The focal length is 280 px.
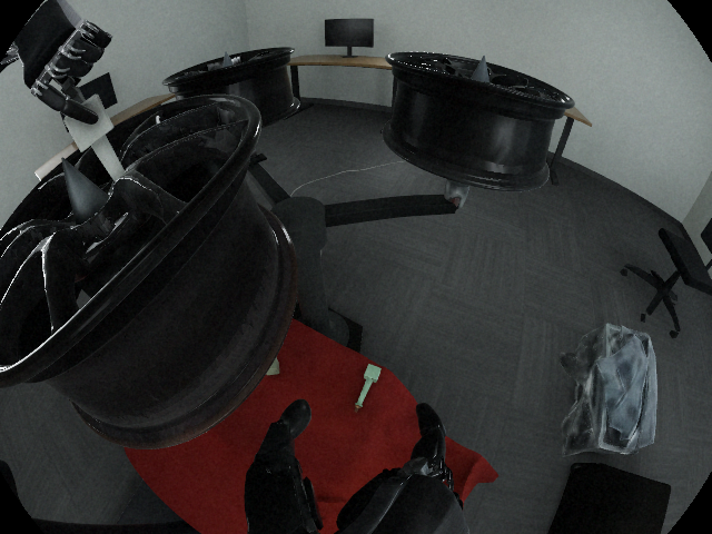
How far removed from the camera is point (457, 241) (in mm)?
1604

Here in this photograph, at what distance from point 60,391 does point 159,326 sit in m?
0.160

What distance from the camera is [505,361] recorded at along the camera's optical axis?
1101 millimetres

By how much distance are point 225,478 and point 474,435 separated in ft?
2.915

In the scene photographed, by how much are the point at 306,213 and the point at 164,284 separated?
0.564 m

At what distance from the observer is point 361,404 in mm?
765

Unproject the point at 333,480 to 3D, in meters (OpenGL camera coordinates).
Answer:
(-0.063, -0.589, -0.626)

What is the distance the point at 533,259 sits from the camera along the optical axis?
4.971ft

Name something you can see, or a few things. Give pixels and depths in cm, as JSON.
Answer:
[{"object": "crumpled plastic container", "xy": [603, 374], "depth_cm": 79.2}, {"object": "white block-headed rod", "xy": [86, 130], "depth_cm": 15.4}]

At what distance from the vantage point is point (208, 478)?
22.58 inches

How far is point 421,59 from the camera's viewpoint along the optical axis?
57.5 centimetres

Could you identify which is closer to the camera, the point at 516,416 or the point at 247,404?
the point at 247,404

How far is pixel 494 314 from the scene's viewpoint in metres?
1.268

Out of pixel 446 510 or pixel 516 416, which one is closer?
pixel 446 510

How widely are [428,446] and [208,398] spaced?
9.20 inches

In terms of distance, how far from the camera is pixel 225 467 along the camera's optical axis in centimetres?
60.4

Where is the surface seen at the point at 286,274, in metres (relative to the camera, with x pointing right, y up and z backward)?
(-0.090, -0.009, -0.357)

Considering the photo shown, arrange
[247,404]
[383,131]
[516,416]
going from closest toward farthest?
[383,131]
[247,404]
[516,416]
